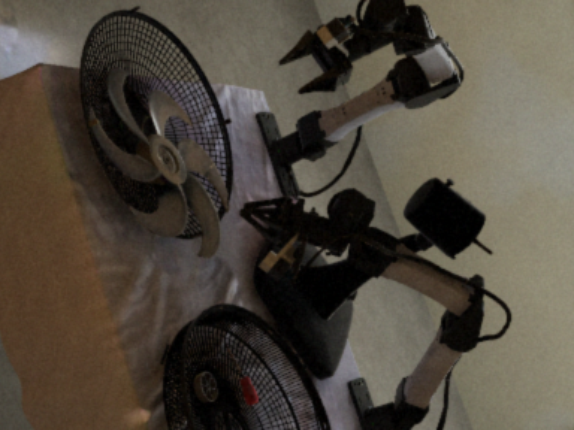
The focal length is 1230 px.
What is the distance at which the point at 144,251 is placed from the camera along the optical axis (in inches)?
84.86

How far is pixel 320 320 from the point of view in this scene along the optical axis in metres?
2.52

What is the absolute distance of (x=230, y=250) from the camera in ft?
7.90

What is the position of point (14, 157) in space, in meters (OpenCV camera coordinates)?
(-0.470, -0.099, 2.100)

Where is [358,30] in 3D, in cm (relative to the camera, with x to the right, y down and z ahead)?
(12.4, -32.1, 214.0)

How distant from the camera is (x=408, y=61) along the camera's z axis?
97.99 inches

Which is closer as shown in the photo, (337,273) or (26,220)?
(26,220)

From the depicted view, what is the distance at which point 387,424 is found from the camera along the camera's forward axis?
2577 millimetres

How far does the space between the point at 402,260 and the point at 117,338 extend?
1.908ft

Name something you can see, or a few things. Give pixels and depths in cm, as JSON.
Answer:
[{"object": "silver fan blades", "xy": [162, 161], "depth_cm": 219.3}, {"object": "round fan nut", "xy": [210, 388], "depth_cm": 210.0}]

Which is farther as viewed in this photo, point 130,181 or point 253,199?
point 253,199

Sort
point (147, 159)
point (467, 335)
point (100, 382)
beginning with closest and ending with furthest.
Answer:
point (100, 382) < point (147, 159) < point (467, 335)

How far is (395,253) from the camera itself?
2.26m

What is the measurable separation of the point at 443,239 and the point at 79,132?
2.360 feet

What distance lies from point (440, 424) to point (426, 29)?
815 mm

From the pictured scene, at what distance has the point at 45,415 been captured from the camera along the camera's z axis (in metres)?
2.07

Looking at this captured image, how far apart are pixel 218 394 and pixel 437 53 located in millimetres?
768

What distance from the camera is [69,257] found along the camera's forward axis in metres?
2.04
